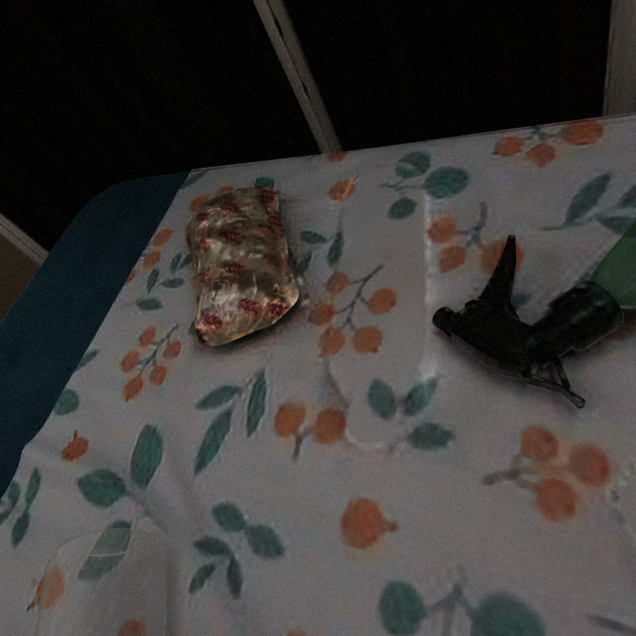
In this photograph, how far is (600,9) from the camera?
438 millimetres

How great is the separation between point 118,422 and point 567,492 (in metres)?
0.307

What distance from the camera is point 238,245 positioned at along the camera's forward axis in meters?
0.378

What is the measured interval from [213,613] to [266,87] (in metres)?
0.738

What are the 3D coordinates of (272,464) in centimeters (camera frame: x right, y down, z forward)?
(-2.8, 9.2, 29.7)

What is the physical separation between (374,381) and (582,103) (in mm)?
429

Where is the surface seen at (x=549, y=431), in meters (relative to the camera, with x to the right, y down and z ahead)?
(0.120, 0.059, 0.246)

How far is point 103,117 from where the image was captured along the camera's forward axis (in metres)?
0.615

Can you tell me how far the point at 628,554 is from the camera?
0.207m

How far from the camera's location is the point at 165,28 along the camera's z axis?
0.626 m

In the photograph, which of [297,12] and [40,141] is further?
[297,12]

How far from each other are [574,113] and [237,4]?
1.579 feet

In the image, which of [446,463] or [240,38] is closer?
[446,463]

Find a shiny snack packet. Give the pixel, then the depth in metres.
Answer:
[241,288], 0.352 metres

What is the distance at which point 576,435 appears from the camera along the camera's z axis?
240 millimetres

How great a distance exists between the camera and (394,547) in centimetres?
24.5

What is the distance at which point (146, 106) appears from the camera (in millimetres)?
649
